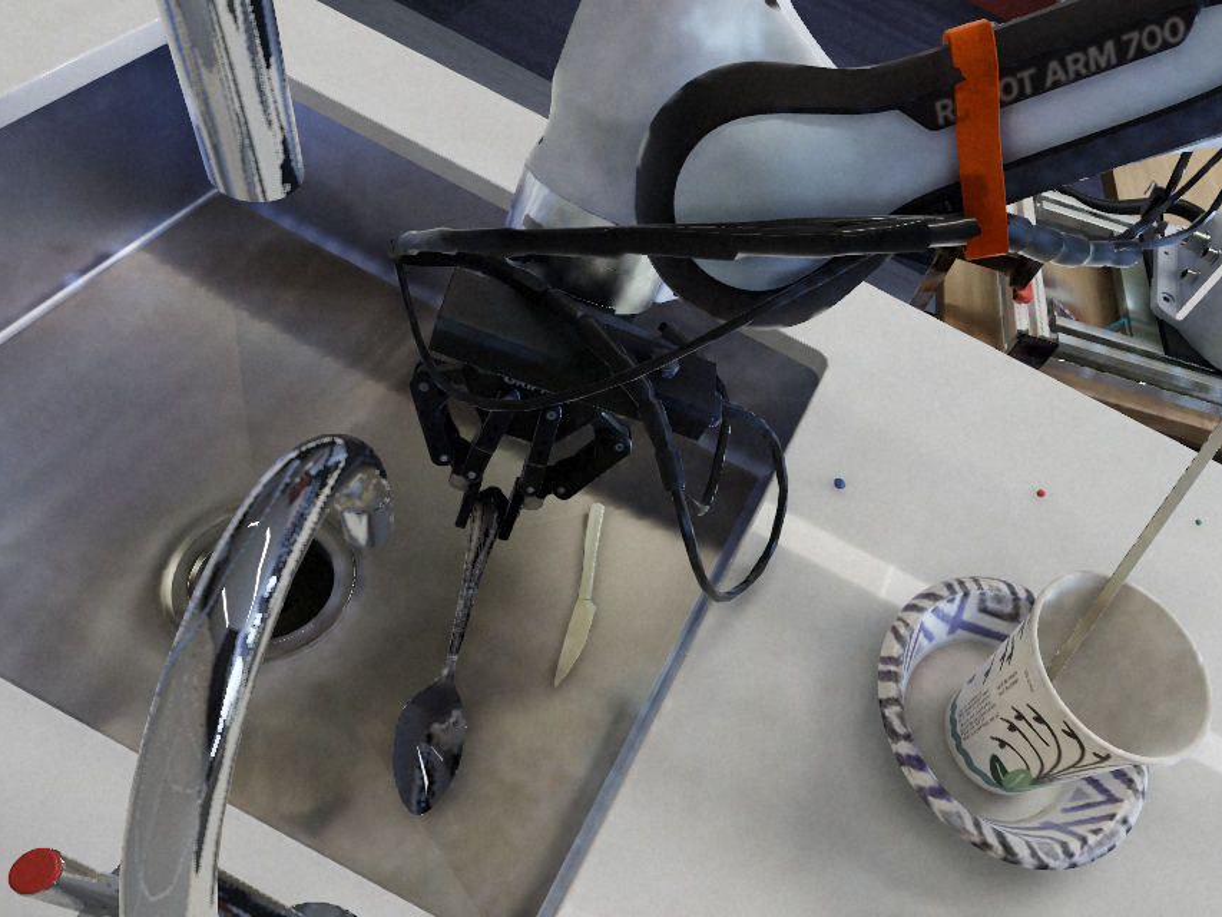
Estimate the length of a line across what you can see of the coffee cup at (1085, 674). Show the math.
Real span ≈ 12.4 cm
Opposite edges: (949, 700), (1200, 653)
Span in pixels = sqrt((1200 - 949)^2 + (700 - 653)^2) = 255 px
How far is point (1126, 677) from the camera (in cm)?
41.7
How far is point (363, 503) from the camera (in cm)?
26.5
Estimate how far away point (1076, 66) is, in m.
0.28
